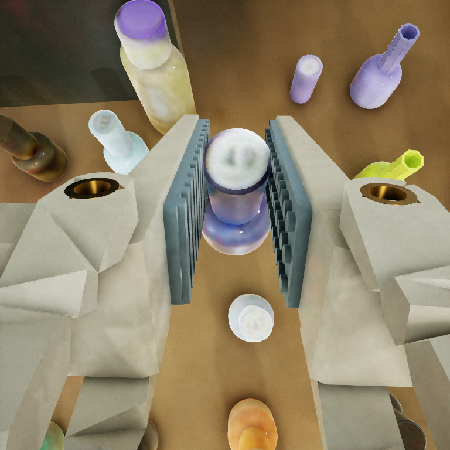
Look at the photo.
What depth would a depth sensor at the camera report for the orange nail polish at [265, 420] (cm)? 20.9 cm
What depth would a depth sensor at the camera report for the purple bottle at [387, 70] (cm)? 24.0 cm
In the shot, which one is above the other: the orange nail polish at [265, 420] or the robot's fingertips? the robot's fingertips
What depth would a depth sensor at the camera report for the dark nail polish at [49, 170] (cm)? 25.2 cm
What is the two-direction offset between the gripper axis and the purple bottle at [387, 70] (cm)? right: 10.2 cm / up: 0.5 cm
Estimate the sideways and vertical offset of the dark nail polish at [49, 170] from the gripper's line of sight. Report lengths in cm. left: 13.3 cm / down: 5.9 cm
